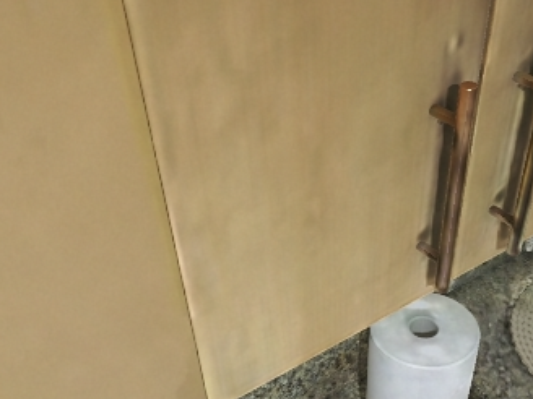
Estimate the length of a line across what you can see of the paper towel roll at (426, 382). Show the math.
Real span ≈ 15.3 cm
Edges: (367, 371), (469, 391)
Span in pixels = √((469 − 367)² + (391 − 371)²) = 104 px
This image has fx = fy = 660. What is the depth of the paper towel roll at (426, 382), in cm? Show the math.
Depth = focal length × real span ÷ span in pixels = 660 × 15.3 ÷ 104 = 97.1 cm
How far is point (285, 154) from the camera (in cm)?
45.8
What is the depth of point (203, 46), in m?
0.383
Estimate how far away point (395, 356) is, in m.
0.974
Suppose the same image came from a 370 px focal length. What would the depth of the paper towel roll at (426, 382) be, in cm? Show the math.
Depth = focal length × real span ÷ span in pixels = 370 × 15.3 ÷ 104 = 54.4 cm
